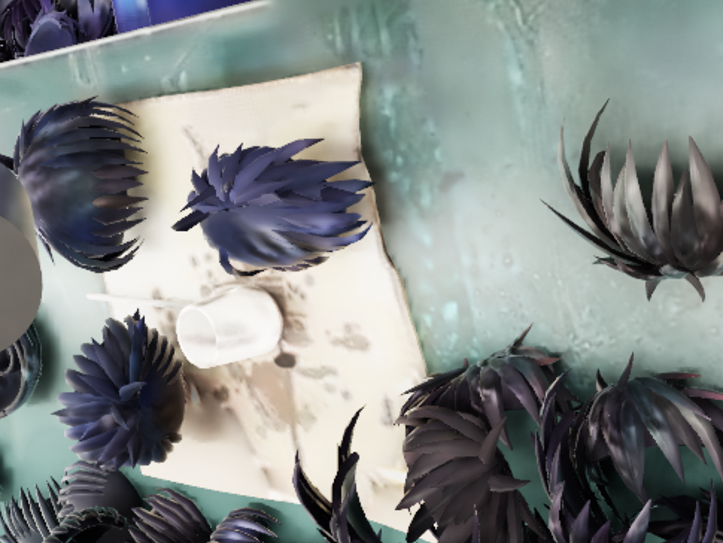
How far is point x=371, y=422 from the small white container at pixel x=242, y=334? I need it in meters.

Roughly 0.06 m

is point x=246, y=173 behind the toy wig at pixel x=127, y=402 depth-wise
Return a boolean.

False

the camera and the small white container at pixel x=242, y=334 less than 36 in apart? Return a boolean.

True

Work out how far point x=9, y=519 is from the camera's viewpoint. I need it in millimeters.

Roughly 560 mm

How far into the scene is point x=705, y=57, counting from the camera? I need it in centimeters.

Roughly 30 cm

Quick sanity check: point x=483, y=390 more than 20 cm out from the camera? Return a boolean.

True

